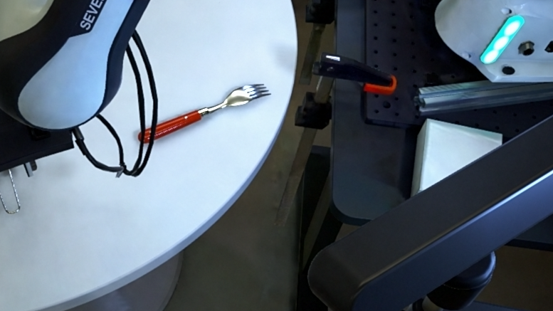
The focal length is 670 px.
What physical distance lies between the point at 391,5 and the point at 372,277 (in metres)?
0.74

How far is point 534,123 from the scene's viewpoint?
2.882 ft

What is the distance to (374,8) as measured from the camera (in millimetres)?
962

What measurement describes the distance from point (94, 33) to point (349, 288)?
28.0cm

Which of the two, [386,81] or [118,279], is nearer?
[118,279]

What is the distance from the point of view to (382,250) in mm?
301

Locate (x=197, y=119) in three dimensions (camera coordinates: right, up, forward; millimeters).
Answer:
(-103, 47, 869)

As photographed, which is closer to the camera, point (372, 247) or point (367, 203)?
point (372, 247)

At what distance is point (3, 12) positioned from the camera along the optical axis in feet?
1.62

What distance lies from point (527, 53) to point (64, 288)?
2.000 ft

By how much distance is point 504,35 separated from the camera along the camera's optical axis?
31.92 inches

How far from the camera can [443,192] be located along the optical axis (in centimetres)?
32.7

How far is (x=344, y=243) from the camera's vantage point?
310 millimetres

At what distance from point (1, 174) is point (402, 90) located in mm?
516

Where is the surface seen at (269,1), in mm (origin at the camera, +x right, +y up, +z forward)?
(-12, 230, 1019)

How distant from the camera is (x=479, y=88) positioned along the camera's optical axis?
874mm

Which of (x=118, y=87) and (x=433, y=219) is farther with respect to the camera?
(x=118, y=87)
